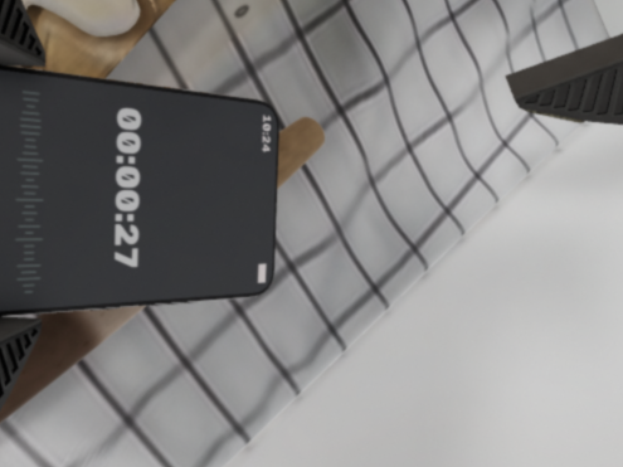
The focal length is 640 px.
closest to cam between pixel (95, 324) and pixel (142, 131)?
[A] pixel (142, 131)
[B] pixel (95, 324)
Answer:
[A] pixel (142, 131)
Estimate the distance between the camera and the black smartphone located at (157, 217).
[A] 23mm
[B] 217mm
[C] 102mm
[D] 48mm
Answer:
[B] 217mm
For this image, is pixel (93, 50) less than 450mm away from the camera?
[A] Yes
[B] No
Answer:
[A] Yes
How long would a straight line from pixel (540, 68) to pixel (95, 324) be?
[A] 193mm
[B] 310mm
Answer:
[A] 193mm
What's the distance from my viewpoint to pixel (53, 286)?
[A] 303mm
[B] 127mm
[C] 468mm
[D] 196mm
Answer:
[D] 196mm
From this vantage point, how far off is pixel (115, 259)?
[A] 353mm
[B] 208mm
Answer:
[B] 208mm
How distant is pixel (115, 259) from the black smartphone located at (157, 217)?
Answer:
21mm
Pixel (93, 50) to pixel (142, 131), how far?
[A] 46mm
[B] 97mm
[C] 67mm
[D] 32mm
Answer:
[C] 67mm
